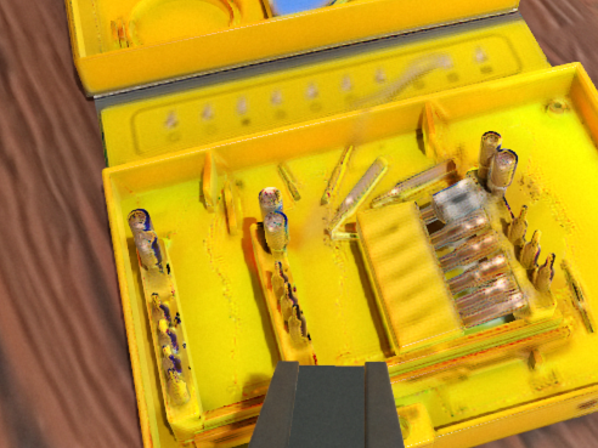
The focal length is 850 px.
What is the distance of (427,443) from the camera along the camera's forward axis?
197 mm

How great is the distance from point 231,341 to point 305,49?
108 mm

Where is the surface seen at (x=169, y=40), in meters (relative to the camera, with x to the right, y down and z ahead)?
(-0.040, -0.057, 0.269)

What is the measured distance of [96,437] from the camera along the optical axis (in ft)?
0.715

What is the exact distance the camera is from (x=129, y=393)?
0.224 m

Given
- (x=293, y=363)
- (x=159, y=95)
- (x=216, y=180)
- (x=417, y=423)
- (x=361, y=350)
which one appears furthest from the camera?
(x=159, y=95)

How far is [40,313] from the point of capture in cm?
23.9

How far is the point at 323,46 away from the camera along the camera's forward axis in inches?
11.41

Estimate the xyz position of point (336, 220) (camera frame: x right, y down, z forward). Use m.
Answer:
(0.011, -0.001, 0.241)

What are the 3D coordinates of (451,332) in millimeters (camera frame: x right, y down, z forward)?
(38, 27, 210)

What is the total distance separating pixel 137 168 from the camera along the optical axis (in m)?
0.248

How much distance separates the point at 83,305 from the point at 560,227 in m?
0.137

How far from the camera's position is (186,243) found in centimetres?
24.7

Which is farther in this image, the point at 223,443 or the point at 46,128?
the point at 46,128

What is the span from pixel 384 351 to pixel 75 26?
5.70 inches

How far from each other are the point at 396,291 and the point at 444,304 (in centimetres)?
1.2

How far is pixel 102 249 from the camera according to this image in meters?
0.250

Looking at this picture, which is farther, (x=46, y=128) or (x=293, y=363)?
(x=46, y=128)

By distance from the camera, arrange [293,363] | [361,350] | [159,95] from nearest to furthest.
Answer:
[293,363] → [361,350] → [159,95]

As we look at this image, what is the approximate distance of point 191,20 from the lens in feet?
0.968

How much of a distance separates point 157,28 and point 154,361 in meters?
0.123

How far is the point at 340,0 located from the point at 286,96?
45 mm

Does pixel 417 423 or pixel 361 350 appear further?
pixel 361 350
